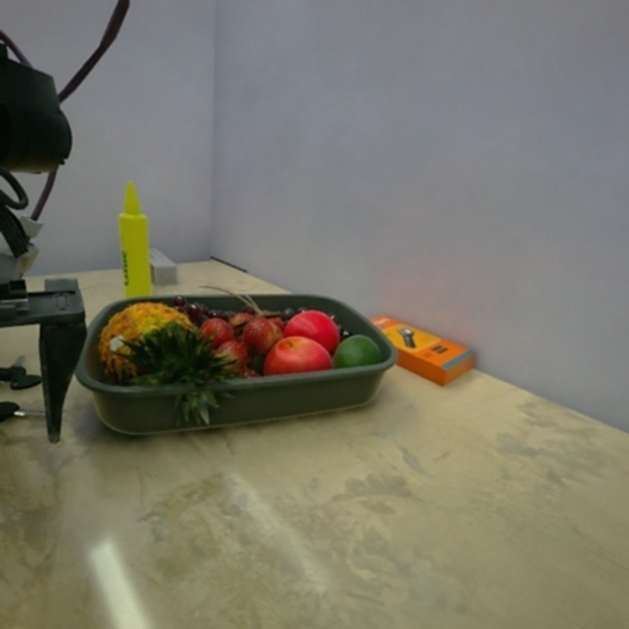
What is the depth value of the orange box at pixel x=434, y=360? Answer: 0.521 m from the camera.
What is the depth value of the yellow glue bottle at pixel x=133, y=249? Answer: 0.593 m from the camera.
What is the depth value of the spot at pixel x=420, y=199? Answer: 0.590 m from the camera.
What is the depth value of the pineapple at pixel x=137, y=344? Answer: 0.357 m from the camera.
What is the depth value of the spot at pixel x=209, y=46? Answer: 0.908 m from the camera.
